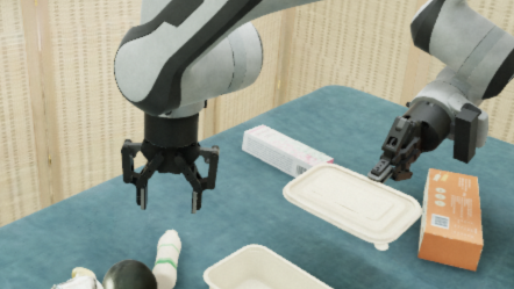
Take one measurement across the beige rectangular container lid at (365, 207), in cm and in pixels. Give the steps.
Actual size ≈ 18.4 cm
Edges: (302, 173), (406, 229)
Apparent size = √((406 − 302)² + (229 − 173)²) = 118 px
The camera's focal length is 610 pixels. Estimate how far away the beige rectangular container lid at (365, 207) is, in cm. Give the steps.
Distance from the camera = focal length × actual size / apparent size = 610 × 18.4 / 118 = 95.1 cm
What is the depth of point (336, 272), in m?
0.960
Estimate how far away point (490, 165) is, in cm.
129.9
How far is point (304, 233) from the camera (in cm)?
104.7
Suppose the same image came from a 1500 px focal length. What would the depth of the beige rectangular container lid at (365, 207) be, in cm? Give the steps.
Distance from the camera = focal length × actual size / apparent size = 1500 × 18.4 / 118 = 233.9 cm
